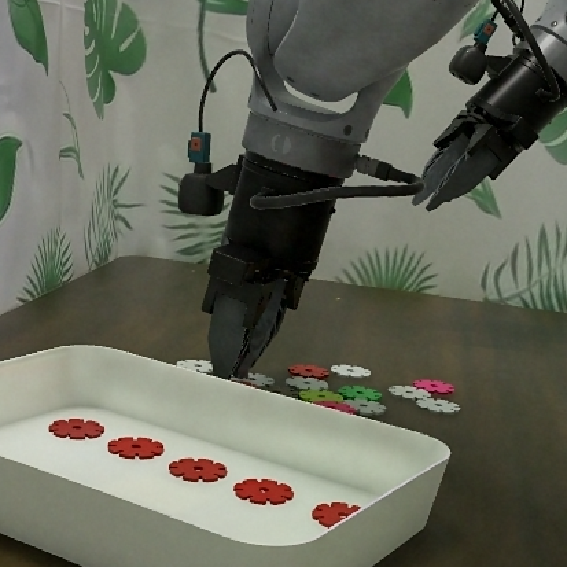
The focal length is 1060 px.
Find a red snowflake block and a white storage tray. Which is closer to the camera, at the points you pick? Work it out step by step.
Red snowflake block: pixel (181, 467), depth ~ 58.3 cm
White storage tray: pixel (227, 562), depth ~ 41.7 cm
Compare the depths: 41.7 < 58.3
Closer: white storage tray
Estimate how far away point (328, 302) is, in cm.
110.2
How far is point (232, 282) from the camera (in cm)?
65.8
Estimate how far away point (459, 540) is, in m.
0.543
